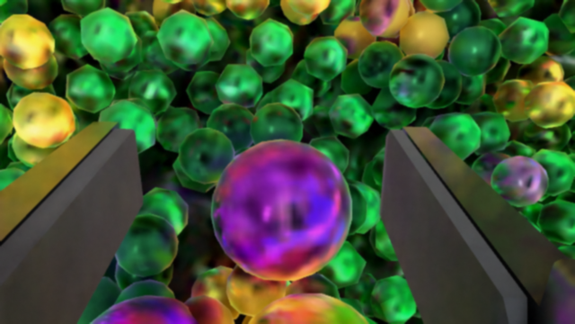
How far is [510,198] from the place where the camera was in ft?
0.39

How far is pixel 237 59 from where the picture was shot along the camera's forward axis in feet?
0.50

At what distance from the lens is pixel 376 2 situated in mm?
118

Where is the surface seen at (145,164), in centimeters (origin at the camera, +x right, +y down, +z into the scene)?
(-4.2, 0.1, 13.3)

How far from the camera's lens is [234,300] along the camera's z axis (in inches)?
3.92

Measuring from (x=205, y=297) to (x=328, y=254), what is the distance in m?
0.03

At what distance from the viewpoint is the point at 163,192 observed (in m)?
0.11

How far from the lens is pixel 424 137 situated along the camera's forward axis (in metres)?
0.07

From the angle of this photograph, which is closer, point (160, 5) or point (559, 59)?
point (160, 5)

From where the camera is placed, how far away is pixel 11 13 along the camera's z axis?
0.13 m

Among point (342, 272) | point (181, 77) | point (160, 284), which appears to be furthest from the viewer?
point (181, 77)

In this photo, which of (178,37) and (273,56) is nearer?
(178,37)

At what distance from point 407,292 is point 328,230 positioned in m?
0.05

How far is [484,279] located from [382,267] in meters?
0.11

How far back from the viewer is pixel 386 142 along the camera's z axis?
7.5 cm

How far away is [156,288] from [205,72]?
6.9 centimetres

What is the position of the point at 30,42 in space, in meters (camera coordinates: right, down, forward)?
(-0.065, -0.030, 0.113)
